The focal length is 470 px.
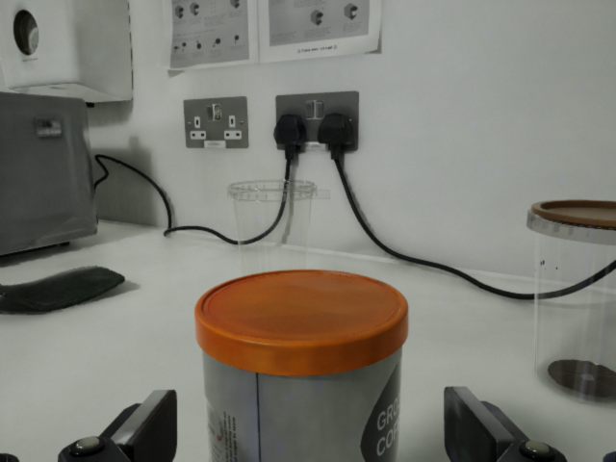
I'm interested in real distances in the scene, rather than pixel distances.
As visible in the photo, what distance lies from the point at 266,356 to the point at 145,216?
0.897 m

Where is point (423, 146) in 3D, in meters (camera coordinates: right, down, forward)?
(0.159, -0.115, 0.647)

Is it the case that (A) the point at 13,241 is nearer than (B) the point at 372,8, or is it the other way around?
(B) the point at 372,8

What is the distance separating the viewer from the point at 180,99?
86.3 cm

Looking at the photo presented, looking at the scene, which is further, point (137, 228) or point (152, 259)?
point (137, 228)

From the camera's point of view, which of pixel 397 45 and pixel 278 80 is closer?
pixel 397 45

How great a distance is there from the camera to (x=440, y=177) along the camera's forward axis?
25.31 inches

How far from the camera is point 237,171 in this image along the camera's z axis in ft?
2.705

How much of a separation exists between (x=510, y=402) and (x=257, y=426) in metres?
0.260

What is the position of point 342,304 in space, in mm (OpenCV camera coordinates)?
(12, 26, 166)

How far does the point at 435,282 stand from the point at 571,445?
0.322 meters

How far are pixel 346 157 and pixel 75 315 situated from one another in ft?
1.378

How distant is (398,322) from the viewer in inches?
5.89

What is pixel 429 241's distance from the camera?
66.7 cm

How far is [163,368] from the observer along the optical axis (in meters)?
0.393

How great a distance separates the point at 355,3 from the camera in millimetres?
659

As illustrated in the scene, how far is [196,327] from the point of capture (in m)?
0.156
